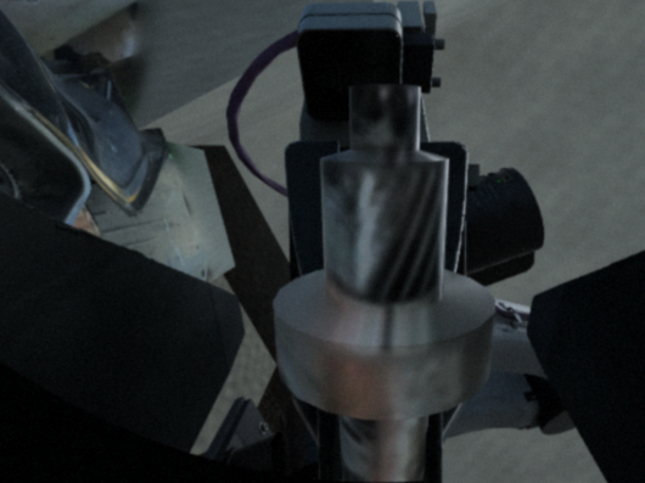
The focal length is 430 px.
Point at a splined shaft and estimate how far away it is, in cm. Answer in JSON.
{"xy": [343, 342], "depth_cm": 7.3}
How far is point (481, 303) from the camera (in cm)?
9.0
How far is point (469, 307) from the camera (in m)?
0.09
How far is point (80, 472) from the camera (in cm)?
1.6
